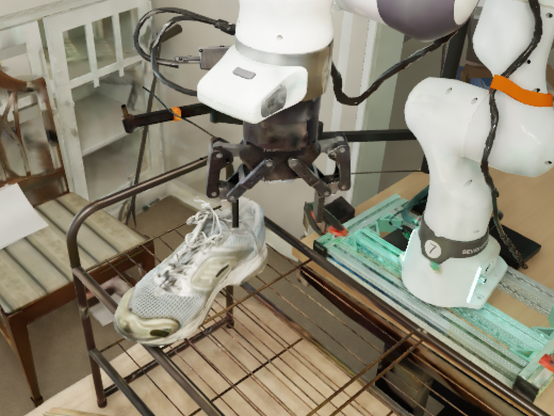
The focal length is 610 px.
[request] Can you tell how far the wooden chair at 25,288 is from the camera? Measure in metres. Format: JSON
[reply] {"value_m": 1.73}
[request] Which has the lower depth value, the spot at pixel 428,382 or the spot at pixel 91,232? Format: JSON
[reply] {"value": "spot at pixel 428,382"}
[request] Estimate, in the real 3D scene, the distance from the wooden chair at 25,288 to the spot at pixel 443,79. Measure in metres. Format: JSON
[reply] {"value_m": 1.30}
